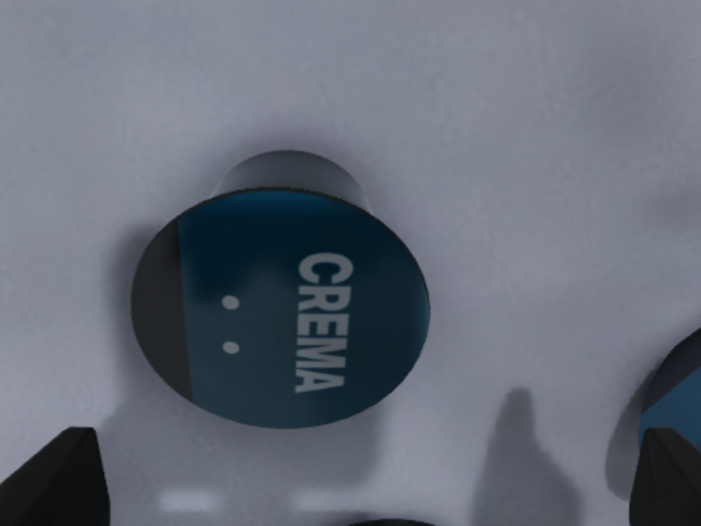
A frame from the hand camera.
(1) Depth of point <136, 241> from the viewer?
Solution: Roughly 6.2 inches.
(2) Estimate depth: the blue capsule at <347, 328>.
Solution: The depth is 5.2 inches.
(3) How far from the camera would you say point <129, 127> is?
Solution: The camera is 5.7 inches from point <129, 127>.
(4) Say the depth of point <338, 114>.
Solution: Around 5.7 inches.
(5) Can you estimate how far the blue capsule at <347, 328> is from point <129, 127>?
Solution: 1.7 inches or so.
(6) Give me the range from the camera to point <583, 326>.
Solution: The camera is 6.5 inches from point <583, 326>.
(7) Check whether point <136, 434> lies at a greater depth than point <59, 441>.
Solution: Yep
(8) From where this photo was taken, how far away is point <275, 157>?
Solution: Approximately 5.6 inches.
